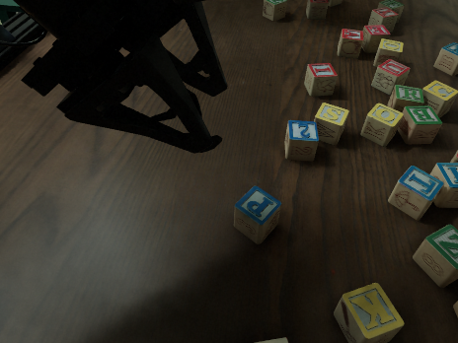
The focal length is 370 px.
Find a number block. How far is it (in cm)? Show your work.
Location: (298, 144)
Edges: (300, 160), (303, 121)
Size in the image = sqrt((303 - 300)^2 + (160 - 121)^2) = 39 px
Physical size: about 4.1 cm
Distance from the camera = focal length * physical size / size in the image = 370 * 4.1 / 39 = 38.9 cm
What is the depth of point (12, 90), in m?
0.481
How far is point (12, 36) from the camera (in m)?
0.543
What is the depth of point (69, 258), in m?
0.306
